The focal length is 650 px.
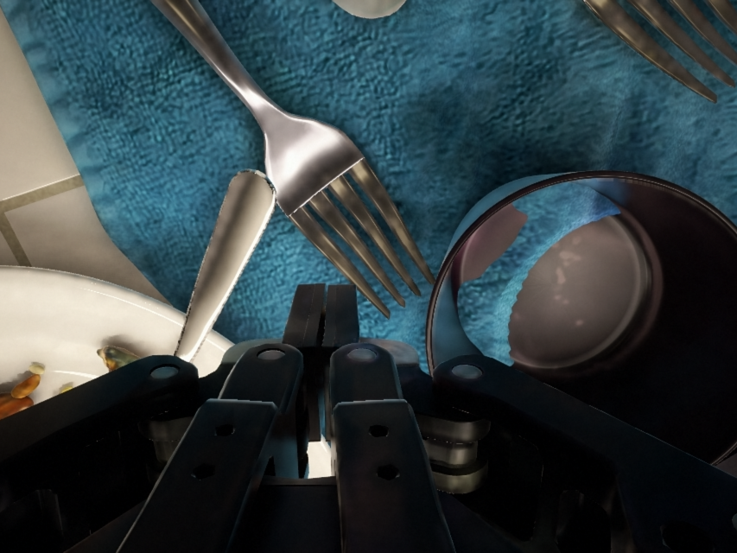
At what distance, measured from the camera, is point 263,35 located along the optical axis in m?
0.185

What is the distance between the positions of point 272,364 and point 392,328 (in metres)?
0.099

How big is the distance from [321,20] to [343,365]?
0.367 ft

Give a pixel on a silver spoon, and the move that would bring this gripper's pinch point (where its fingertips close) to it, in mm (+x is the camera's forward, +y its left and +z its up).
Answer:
[244,213], offset (11, 23, 28)

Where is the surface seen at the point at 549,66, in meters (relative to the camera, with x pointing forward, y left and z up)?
(0.184, -0.051, 0.060)

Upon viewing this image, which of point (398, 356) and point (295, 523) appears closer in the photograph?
point (295, 523)

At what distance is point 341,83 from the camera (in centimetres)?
18.8

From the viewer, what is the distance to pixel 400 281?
0.681 ft

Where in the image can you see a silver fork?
[304, 174]

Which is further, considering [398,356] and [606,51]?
[606,51]

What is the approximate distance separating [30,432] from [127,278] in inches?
4.87

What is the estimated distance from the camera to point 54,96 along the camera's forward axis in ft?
0.614

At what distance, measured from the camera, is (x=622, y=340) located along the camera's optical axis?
0.714 ft

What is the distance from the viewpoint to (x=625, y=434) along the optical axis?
3.76 inches

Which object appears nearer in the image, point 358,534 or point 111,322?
point 358,534

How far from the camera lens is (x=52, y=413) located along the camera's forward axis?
0.100 meters

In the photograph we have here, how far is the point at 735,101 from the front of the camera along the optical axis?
0.192m

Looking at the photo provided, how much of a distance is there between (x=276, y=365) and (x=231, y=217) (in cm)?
7.3

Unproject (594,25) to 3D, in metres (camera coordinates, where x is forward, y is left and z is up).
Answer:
(0.181, -0.063, 0.070)
